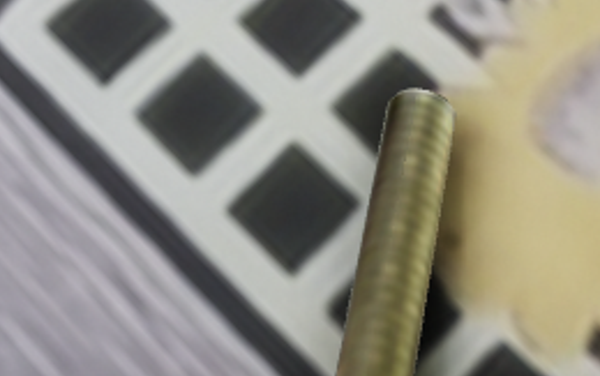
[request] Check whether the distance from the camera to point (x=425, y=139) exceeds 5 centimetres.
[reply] yes
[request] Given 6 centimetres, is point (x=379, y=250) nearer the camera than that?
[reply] no
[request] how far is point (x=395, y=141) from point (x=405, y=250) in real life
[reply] 1.5 centimetres
